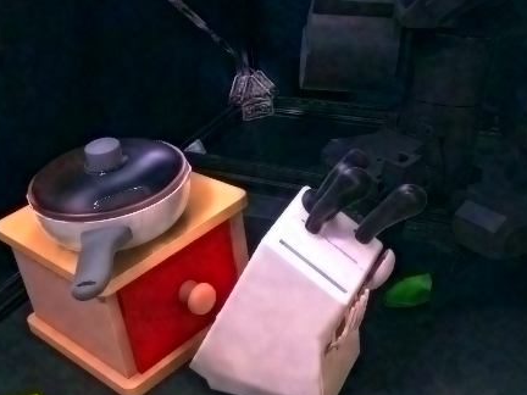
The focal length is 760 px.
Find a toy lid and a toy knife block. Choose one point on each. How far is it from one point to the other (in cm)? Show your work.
Toy lid: at (64, 189), depth: about 53.7 cm
Toy knife block: at (254, 323), depth: about 50.2 cm
Difference in the image plane: about 15.9 cm
Depth difference = 53.7 - 50.2 = 3.5 cm
Distance = sqrt(difference in the image plane^2 + depth difference^2) = sqrt(15.9^2 + 3.5^2) = 16.3 cm
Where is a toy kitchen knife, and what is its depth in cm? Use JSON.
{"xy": [348, 183], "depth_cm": 44.4}
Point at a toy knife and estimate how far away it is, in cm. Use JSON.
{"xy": [401, 209], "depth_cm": 46.0}
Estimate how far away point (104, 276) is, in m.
0.454
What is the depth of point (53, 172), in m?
0.565
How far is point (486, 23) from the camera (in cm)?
49.9
